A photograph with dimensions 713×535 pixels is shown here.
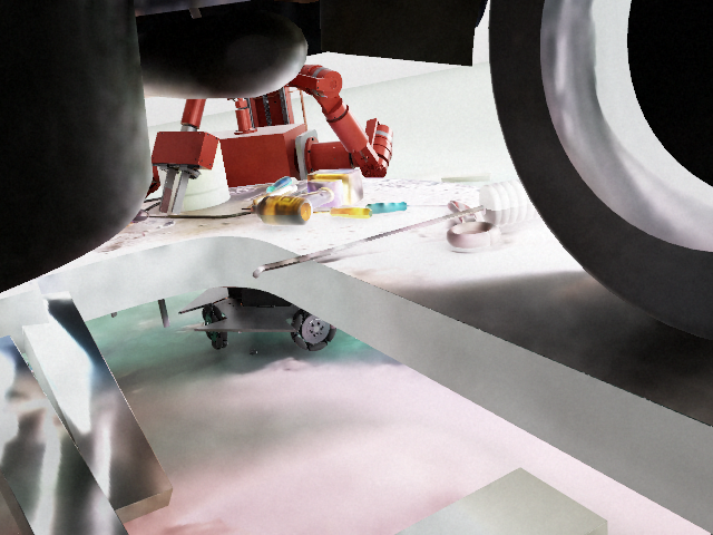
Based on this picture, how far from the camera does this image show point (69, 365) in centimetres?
122.7

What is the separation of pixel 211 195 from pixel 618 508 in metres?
1.10

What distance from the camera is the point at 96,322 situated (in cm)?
257.3

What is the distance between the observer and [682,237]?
94.7cm

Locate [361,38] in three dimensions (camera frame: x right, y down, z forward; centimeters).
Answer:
(0.6, -27.5, 85.9)

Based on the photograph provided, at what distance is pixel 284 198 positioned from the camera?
4.644 feet

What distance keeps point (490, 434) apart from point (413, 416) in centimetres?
19.5

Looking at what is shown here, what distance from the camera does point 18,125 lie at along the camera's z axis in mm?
451

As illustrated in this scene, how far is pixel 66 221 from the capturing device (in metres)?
0.50

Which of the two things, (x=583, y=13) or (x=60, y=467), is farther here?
(x=60, y=467)

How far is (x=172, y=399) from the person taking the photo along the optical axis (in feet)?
6.34

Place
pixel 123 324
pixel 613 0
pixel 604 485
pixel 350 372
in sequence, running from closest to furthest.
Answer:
pixel 613 0 → pixel 604 485 → pixel 350 372 → pixel 123 324

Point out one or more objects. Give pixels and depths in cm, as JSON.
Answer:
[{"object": "slide hammer", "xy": [513, 196], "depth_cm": 122.1}, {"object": "thick ring", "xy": [457, 236], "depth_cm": 116.2}, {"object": "teal handled screwdriver", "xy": [383, 208], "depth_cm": 143.4}]

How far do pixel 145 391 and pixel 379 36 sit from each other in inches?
57.60

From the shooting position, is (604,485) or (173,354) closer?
(604,485)

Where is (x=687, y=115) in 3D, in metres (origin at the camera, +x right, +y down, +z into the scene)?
(0.383, -0.176, 0.842)

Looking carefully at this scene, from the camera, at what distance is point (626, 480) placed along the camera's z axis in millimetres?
733

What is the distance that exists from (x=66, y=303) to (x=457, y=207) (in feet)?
2.51
